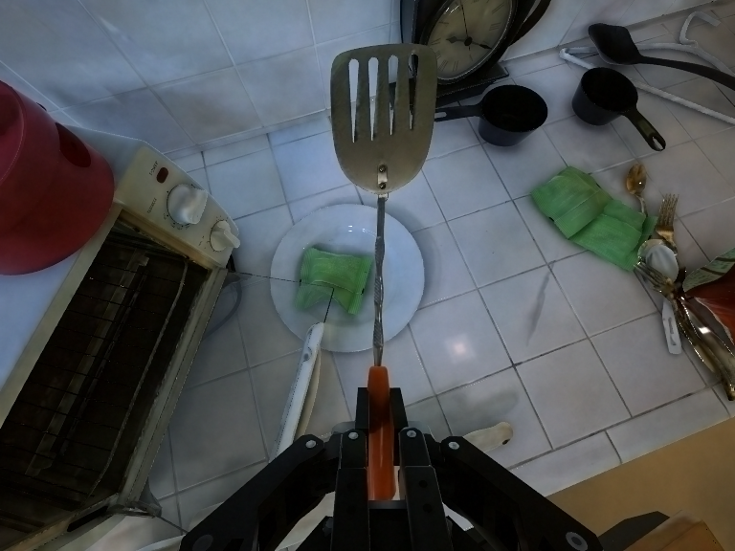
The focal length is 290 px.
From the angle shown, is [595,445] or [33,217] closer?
[33,217]

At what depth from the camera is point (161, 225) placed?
27.7 centimetres

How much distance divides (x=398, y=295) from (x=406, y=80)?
0.843 ft

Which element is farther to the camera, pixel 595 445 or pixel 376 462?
pixel 595 445

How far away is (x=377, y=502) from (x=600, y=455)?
15.67 inches

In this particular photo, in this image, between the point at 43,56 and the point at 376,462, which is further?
the point at 43,56

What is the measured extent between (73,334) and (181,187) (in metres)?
0.26

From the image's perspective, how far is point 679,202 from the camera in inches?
17.65

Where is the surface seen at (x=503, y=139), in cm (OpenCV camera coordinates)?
(21.3, -21.3, 45.1)

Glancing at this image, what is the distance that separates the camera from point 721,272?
1.209ft

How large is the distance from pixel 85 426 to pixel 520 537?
46.0 centimetres

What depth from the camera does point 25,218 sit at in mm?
178

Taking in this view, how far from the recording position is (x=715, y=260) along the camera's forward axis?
1.251 ft

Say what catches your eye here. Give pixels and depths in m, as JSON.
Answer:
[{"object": "metal teaspoon", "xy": [636, 183], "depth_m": 0.453}, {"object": "orange handled slotted spatula", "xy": [384, 166], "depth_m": 0.200}, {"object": "black measuring cup", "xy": [616, 92], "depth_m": 0.483}, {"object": "green packet", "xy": [617, 229], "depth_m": 0.416}]

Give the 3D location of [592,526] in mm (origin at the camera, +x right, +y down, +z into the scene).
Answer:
(849, 947, 1088)

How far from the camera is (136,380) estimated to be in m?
0.35

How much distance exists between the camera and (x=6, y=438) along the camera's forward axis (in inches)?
13.17

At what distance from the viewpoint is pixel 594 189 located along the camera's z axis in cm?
43.7
